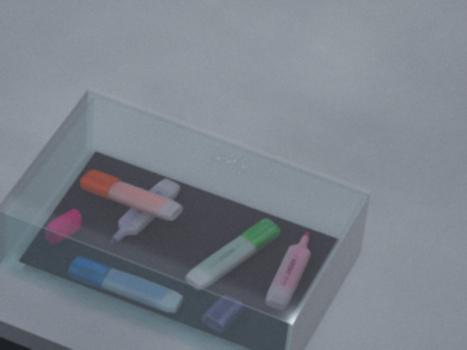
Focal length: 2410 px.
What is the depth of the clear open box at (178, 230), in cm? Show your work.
Actual size ≈ 33.6 cm
Edges: (23, 173), (339, 290)
Size in the image = √((339 − 23)² + (290 − 173)²) = 337 px
Distance = focal length × actual size / size in the image = 2410 × 33.6 / 337 = 240.3 cm
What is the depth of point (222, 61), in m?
2.699
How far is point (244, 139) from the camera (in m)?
2.611
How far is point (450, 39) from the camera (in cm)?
276.9
